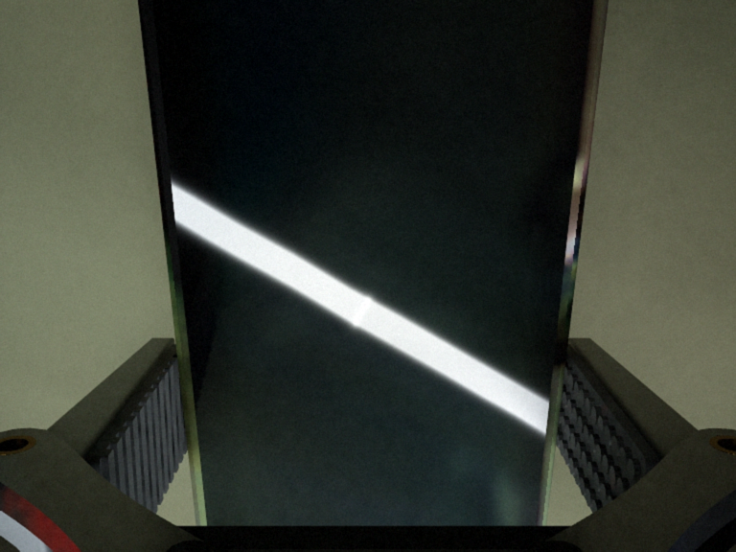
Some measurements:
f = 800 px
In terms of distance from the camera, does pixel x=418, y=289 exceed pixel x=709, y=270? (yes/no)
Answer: no
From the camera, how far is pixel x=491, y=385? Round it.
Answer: 16cm
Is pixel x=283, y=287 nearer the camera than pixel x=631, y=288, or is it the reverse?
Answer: pixel x=283, y=287
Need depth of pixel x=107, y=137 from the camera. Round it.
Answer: 19cm
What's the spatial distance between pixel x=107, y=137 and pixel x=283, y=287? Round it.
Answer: 7cm
